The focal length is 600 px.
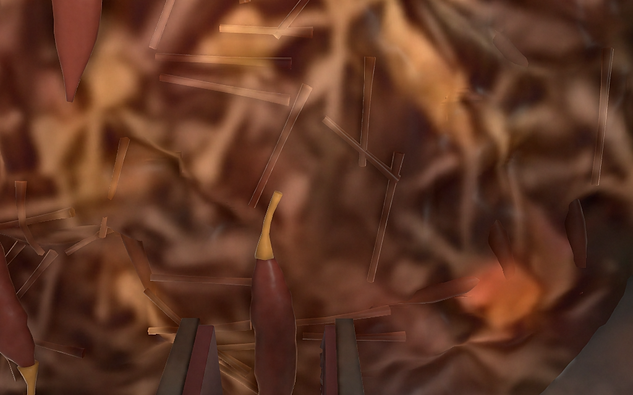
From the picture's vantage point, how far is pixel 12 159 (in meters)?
0.132

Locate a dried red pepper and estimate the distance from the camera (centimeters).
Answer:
(266, 284), 13.2 centimeters

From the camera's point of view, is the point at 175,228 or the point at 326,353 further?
the point at 175,228

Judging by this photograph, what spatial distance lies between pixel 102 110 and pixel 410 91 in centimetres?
6.6

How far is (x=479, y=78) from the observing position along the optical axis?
0.135 m

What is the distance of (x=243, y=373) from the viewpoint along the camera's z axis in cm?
14.4

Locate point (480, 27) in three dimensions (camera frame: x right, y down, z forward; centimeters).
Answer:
(3.9, -4.1, 14.2)

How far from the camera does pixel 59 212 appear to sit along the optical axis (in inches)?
5.24

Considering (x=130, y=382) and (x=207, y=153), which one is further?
(x=130, y=382)

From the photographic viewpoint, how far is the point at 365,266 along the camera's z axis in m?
0.138

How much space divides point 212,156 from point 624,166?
0.296 feet

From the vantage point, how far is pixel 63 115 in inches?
5.07

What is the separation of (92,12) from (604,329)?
13.4 cm

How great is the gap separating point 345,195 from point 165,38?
0.166 ft

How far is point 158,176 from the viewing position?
140 millimetres

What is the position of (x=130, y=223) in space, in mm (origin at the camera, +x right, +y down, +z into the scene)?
(-42, 6, 136)

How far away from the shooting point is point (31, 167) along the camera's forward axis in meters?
0.132
